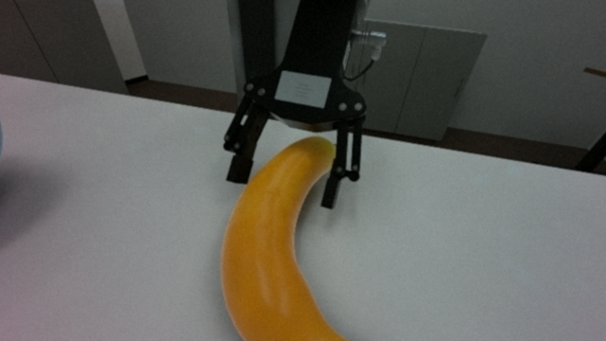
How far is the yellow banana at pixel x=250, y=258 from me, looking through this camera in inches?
4.1 inches
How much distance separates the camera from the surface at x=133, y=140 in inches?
10.0 inches
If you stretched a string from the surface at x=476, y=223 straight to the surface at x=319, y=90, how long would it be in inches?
6.5 inches
